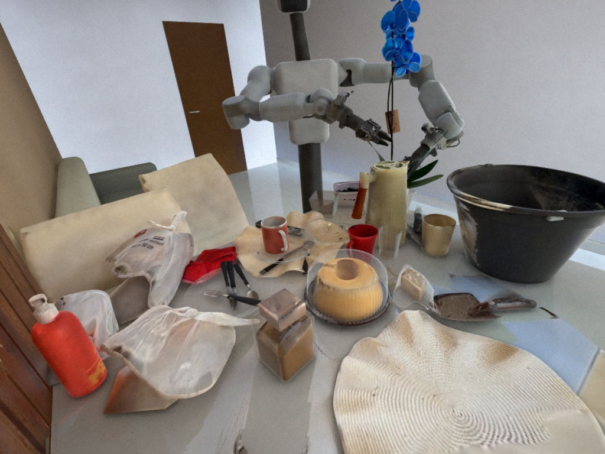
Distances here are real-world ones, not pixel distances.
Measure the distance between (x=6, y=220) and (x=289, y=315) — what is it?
2.846 ft

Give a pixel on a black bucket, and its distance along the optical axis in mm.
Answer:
(503,201), 858 mm

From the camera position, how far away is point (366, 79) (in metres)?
1.36

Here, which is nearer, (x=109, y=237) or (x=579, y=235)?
(x=579, y=235)

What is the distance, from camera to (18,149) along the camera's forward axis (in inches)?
50.55

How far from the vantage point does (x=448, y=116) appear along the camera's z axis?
104.7 cm

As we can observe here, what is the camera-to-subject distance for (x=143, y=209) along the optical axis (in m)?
0.94

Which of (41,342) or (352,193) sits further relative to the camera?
(352,193)

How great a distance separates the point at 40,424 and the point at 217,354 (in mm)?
292

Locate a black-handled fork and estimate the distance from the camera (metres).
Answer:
(253,300), 0.687 metres

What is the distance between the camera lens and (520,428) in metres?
0.43

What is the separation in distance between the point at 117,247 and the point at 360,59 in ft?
4.26

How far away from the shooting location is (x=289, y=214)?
1146 mm

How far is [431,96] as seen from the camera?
113.9 cm

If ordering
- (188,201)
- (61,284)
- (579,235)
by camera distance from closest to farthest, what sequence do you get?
(579,235)
(61,284)
(188,201)

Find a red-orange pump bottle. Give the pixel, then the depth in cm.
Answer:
(54,327), 47.5 cm

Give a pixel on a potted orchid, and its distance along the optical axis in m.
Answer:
(403,11), 0.742 m

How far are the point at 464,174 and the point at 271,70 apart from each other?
1026 mm

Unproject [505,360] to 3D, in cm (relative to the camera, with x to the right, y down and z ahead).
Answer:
(37.5, 24.6, 52.6)

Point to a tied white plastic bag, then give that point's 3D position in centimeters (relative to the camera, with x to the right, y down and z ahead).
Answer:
(162, 275), at (-35.6, 12.4, 72.1)

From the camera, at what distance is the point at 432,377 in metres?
0.52

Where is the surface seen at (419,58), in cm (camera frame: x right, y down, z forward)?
(36.2, -52.3, 88.2)
